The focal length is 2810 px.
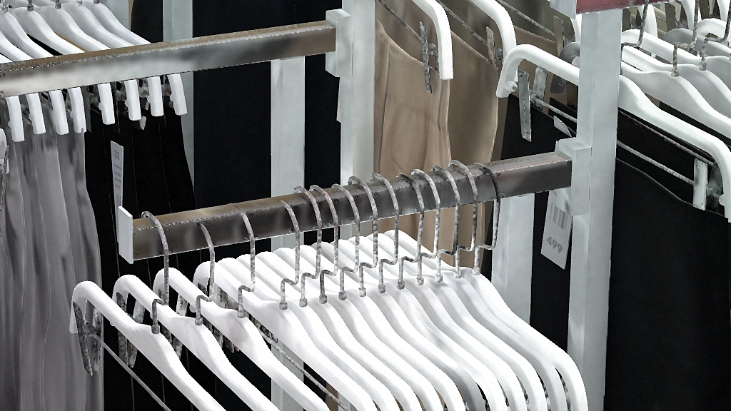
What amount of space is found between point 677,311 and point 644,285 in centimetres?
5.2

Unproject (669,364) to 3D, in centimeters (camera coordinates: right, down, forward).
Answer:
(24.9, 13.1, 229.7)

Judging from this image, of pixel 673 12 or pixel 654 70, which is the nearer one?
pixel 654 70

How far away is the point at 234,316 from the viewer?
222.0cm

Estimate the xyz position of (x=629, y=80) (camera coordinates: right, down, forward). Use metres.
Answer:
(0.216, -0.102, 2.299)

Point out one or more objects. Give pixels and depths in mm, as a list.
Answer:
- hanging garment (653, 86): 2346 mm

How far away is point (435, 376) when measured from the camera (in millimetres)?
2150

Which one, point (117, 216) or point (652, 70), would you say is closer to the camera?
point (652, 70)

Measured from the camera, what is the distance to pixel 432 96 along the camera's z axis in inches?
99.92

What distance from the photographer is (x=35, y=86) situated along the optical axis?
8.221 ft

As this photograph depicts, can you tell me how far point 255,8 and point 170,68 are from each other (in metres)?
0.414

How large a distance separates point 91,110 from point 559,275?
650mm

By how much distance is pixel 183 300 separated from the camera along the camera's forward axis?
2351 mm

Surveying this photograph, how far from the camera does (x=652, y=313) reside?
7.576ft

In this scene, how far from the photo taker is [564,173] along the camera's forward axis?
2.297 meters

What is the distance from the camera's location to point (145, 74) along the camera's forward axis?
2.551 m

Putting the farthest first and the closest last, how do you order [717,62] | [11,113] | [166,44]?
[11,113], [166,44], [717,62]

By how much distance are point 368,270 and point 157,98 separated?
22.64 inches
